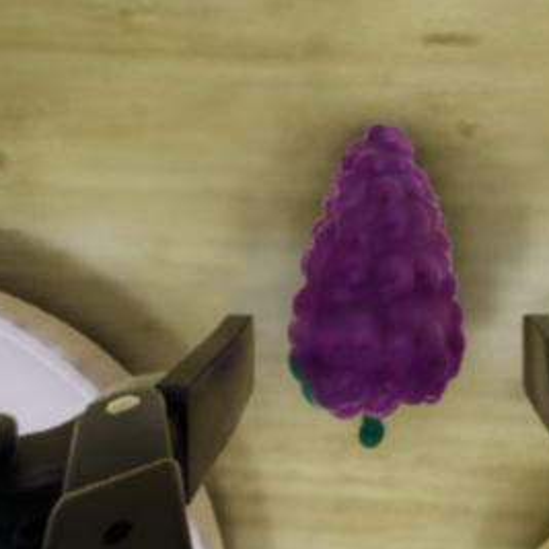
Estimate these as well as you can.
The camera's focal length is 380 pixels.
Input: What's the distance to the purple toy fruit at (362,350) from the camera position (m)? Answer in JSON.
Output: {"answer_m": 0.088}
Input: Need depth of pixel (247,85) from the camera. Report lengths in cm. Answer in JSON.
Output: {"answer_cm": 12.2}
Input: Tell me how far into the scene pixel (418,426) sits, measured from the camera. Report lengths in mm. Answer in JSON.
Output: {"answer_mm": 141}
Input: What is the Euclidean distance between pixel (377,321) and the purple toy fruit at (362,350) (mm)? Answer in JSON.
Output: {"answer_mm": 7}
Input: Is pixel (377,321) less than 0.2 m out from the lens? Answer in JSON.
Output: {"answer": true}
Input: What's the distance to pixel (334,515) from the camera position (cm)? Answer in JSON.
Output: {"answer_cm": 16.0}
